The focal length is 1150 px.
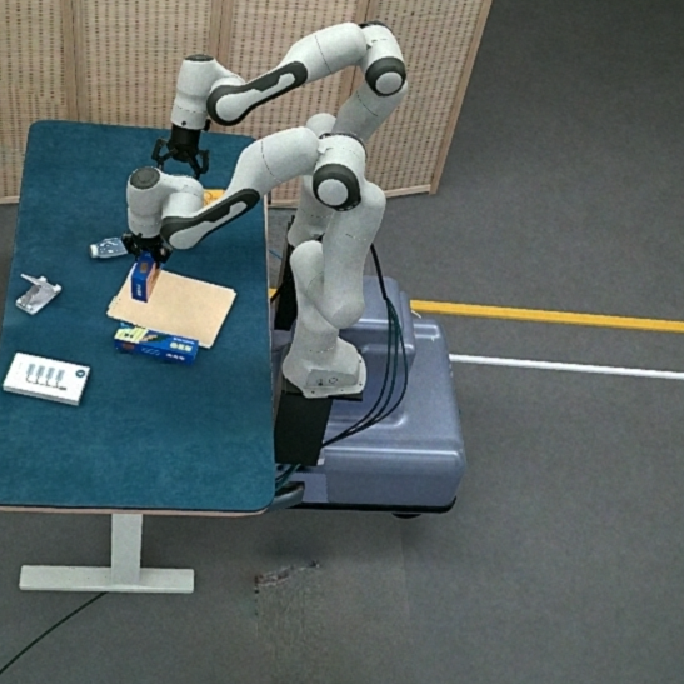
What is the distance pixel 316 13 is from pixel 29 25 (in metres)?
0.95

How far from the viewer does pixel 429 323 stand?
3715 millimetres

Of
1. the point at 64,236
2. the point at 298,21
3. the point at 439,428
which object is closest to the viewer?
the point at 64,236

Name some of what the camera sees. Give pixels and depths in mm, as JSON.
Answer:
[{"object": "white box", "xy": [59, 383], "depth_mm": 2889}, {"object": "slim blue cookie box", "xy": [131, 339], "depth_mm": 2993}, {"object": "white phone stand", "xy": [34, 298], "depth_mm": 3075}]

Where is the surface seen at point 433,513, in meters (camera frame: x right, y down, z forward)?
(0.281, 0.528, 3.556)

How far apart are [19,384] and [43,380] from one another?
0.06 meters

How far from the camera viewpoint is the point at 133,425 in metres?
2.87

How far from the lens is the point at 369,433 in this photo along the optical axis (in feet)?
11.20

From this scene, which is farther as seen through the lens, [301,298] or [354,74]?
[354,74]

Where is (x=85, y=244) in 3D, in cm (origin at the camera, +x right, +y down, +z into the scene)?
(-72.3, -27.5, 324.3)

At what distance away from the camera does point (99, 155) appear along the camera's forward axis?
3492 mm

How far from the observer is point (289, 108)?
4179 mm

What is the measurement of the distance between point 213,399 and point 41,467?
46.6cm

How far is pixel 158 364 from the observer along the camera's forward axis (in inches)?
118.29

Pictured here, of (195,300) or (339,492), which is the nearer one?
(195,300)

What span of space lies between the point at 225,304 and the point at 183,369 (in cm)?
25.8

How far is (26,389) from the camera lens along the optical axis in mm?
2861

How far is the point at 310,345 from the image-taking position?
2.91 metres
